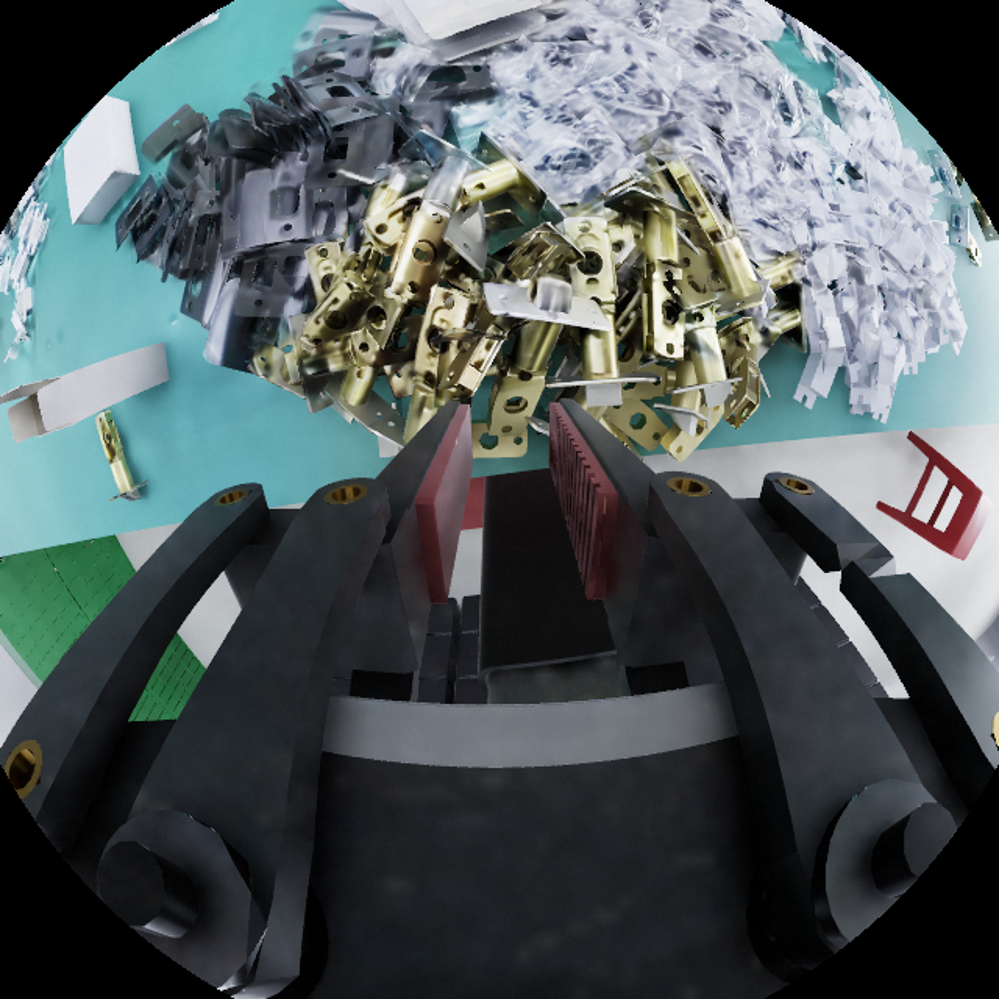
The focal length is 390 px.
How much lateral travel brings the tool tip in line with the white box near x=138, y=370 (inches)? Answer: 11.1 inches to the left
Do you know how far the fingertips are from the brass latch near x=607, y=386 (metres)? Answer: ~0.088 metres
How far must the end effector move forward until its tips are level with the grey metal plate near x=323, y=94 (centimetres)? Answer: ~10.2 centimetres
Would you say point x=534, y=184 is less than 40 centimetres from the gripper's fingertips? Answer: yes
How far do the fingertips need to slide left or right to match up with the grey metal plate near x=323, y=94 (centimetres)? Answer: 11.2 centimetres to the left
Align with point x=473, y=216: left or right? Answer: left
